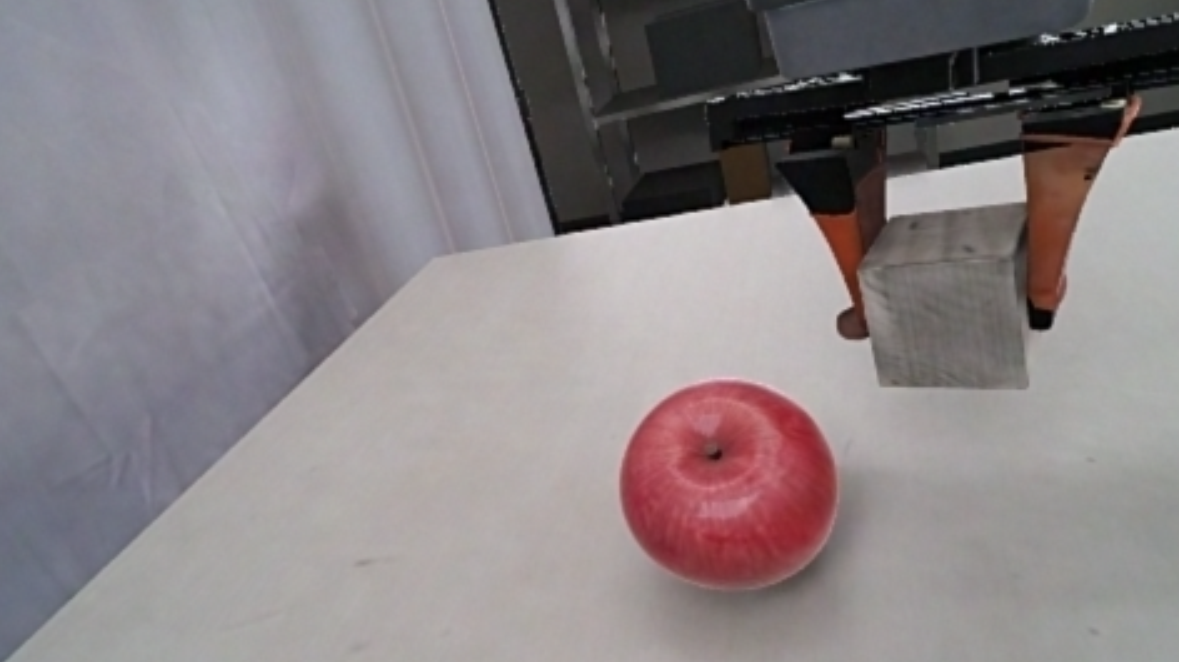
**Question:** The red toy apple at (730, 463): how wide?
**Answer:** It measures about 0.077 meters.

